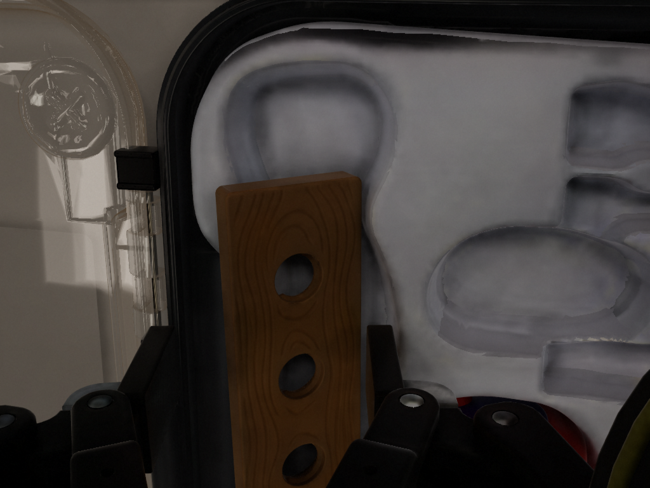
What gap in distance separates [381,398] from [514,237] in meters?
0.074

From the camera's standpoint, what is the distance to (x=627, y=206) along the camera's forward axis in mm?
180

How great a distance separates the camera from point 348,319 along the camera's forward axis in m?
0.191

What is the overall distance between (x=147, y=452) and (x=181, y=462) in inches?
2.64

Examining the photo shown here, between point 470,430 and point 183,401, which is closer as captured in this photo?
point 470,430

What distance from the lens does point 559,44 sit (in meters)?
0.160

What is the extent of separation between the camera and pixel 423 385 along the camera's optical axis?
155mm

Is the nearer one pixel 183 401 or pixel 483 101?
pixel 483 101

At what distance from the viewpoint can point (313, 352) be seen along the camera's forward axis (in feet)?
0.620

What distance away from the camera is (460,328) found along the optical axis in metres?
0.193

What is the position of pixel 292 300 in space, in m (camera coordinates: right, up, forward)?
(-0.009, -0.016, 0.183)

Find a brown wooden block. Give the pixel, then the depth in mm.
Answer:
(270,434), 190 mm

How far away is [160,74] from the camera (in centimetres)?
22.0

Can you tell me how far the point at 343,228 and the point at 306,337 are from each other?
0.108ft

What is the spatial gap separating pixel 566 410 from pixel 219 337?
109mm

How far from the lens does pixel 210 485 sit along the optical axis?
0.768 feet

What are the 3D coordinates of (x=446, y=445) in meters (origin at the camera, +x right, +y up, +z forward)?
(0.025, -0.041, 0.133)

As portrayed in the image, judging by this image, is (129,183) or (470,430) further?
(129,183)
